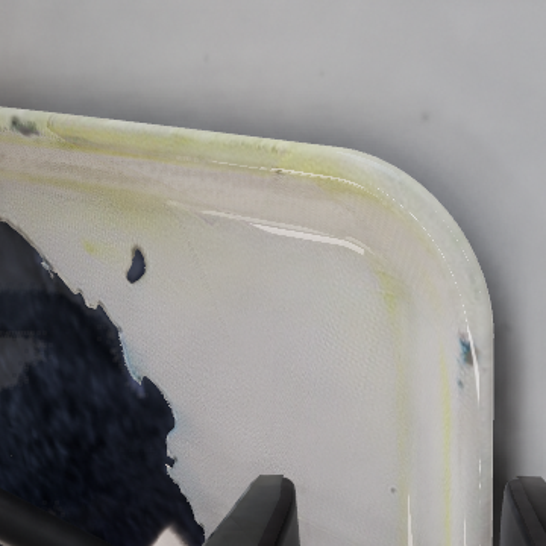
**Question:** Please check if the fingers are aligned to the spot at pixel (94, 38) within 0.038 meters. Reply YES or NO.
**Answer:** NO

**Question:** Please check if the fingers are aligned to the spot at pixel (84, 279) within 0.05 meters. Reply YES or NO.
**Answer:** NO

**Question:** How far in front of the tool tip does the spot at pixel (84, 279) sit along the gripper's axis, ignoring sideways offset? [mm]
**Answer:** 74

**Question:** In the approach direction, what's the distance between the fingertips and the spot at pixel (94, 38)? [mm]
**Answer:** 67

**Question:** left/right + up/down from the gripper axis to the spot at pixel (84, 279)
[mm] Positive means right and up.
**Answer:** [-71, 13]

